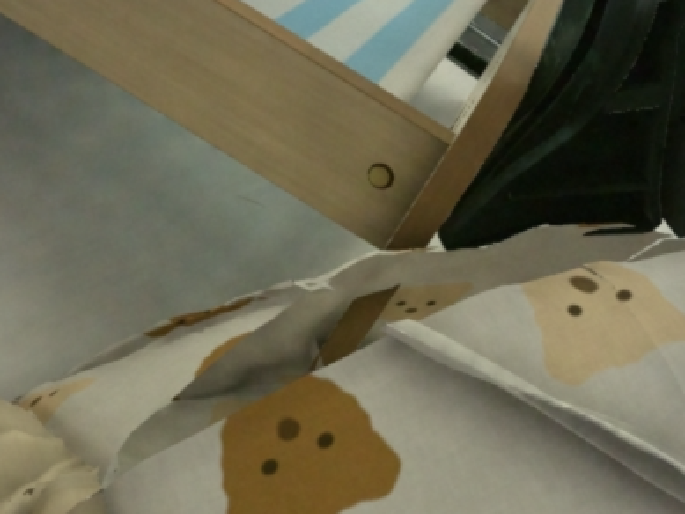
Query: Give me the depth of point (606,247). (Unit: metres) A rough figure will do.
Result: 0.31 m
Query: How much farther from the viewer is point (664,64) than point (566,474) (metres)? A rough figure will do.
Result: 0.08 m
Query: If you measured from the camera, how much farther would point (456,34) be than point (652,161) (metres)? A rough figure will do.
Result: 0.17 m
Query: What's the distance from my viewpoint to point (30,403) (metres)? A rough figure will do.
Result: 0.23 m
